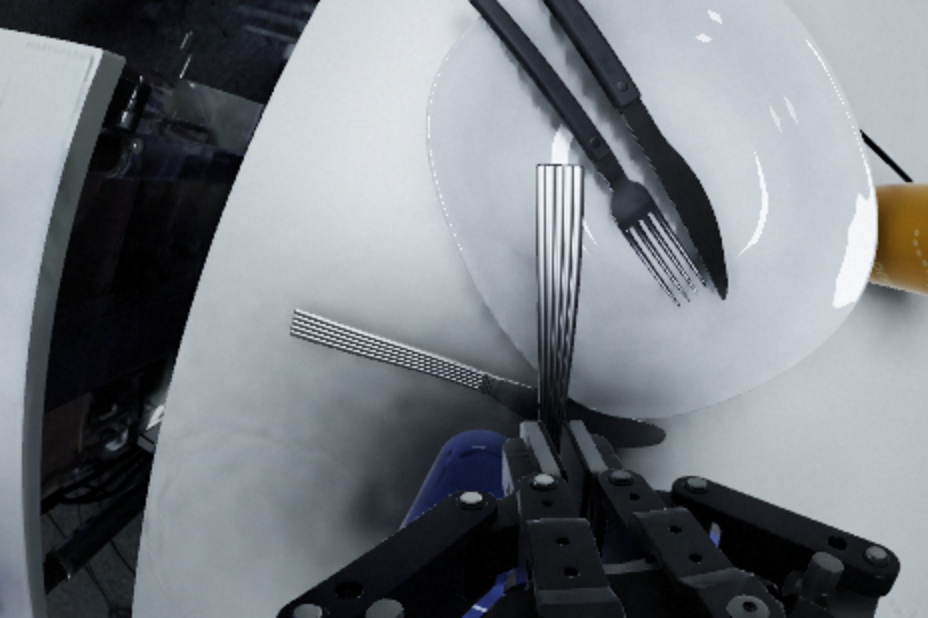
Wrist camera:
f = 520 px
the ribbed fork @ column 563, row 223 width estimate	1.2 centimeters
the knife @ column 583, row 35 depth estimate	18.1 centimeters
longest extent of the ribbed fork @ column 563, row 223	8.3 centimeters
